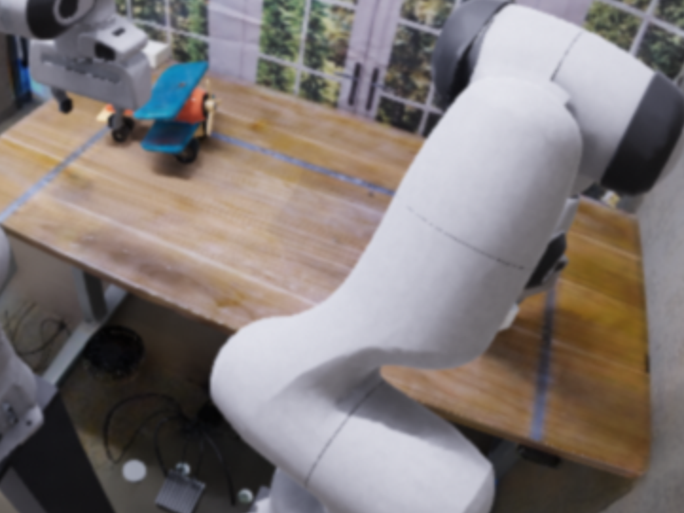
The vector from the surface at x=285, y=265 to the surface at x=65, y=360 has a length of 1.1 m.
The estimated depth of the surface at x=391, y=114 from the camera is 1.4 m.
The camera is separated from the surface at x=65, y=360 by 1.7 m.
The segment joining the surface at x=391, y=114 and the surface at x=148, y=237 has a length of 0.7 m.
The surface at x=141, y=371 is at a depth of 1.8 m.
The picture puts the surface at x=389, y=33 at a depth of 1.3 m.
